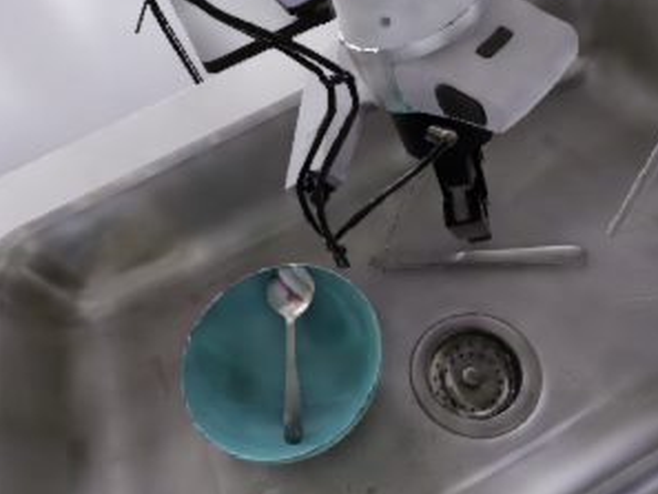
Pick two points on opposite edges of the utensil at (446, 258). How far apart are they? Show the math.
Physical size ≈ 21.9 cm
Endpoints: (368, 261), (586, 255)
Size in the image = √((586 − 368)² + (261 − 255)²) = 218 px
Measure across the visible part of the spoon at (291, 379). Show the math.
Physical size ≈ 15.6 cm
Endpoints: (291, 265), (291, 445)
Size in the image = 445 − 265 = 180 px
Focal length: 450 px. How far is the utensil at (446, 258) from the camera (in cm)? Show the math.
Depth = focal length × physical size / size in the image = 450 × 21.9 / 218 = 45.2 cm
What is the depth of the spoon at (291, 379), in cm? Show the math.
Depth = focal length × physical size / size in the image = 450 × 15.6 / 180 = 39.0 cm
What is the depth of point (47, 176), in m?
0.47
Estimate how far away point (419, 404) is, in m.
0.41
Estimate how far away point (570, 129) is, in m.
0.54
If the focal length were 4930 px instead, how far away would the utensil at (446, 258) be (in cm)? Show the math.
Depth = focal length × physical size / size in the image = 4930 × 21.9 / 218 = 495.3 cm
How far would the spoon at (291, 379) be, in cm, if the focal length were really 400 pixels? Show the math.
Depth = focal length × physical size / size in the image = 400 × 15.6 / 180 = 34.7 cm
